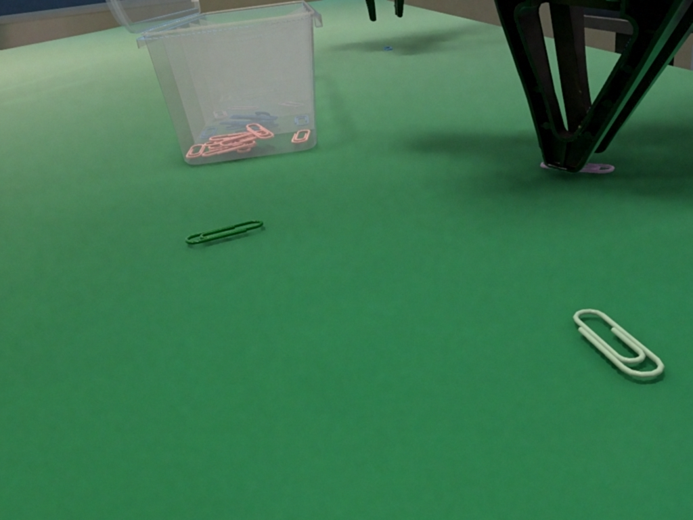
the dark green paper clip at pixel (x=211, y=232) vs the clear compartment box at pixel (x=230, y=84) closest: the dark green paper clip
point (x=522, y=42) camera range: 9.3 inches
nearer the camera, point (x=678, y=9) or point (x=599, y=147): point (x=678, y=9)
far object point (x=647, y=26) vs point (x=609, y=15): point (x=609, y=15)
